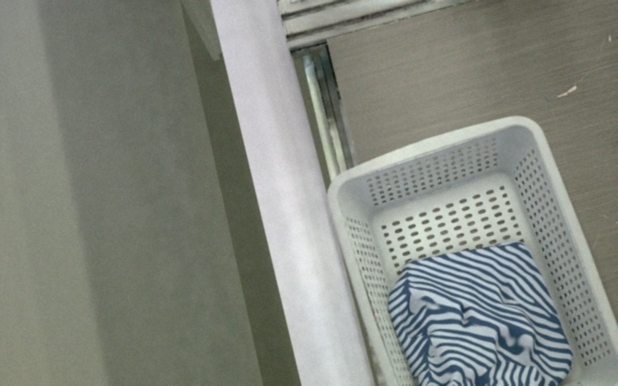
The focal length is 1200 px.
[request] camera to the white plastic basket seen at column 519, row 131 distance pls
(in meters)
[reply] Close to 1.42 meters.
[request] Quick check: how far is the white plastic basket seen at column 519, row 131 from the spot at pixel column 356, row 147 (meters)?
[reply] About 0.22 meters.
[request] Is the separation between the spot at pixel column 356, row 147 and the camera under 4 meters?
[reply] Yes.
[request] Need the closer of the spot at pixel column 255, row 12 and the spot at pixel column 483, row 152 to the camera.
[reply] The closer one is the spot at pixel column 255, row 12.
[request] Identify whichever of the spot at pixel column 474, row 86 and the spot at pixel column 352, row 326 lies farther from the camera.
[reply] The farther one is the spot at pixel column 474, row 86.
